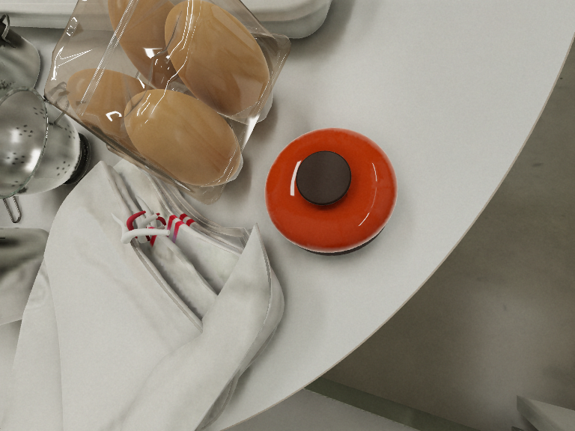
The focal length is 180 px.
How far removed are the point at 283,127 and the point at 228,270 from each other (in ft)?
0.340

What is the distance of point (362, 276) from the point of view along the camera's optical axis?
107mm

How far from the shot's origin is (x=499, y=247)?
2.147 feet

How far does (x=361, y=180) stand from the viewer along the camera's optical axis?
76 mm

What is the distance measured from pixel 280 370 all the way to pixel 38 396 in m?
0.152

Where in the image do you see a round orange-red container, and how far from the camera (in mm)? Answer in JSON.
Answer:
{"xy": [320, 198], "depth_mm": 74}

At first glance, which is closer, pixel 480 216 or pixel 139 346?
pixel 139 346

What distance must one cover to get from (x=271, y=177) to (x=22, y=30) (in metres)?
0.471

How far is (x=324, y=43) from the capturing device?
13.0 cm

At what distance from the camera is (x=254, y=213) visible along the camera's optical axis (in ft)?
0.426

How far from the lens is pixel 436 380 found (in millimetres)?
661

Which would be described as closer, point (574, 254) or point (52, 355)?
point (52, 355)

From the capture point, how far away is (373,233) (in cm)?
8.1

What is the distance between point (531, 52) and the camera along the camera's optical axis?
0.097 meters

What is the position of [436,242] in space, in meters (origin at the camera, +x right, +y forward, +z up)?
(0.081, 0.099, -0.014)

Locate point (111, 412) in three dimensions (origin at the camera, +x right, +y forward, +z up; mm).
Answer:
(-98, 101, -110)

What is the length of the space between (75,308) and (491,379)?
109.8 centimetres
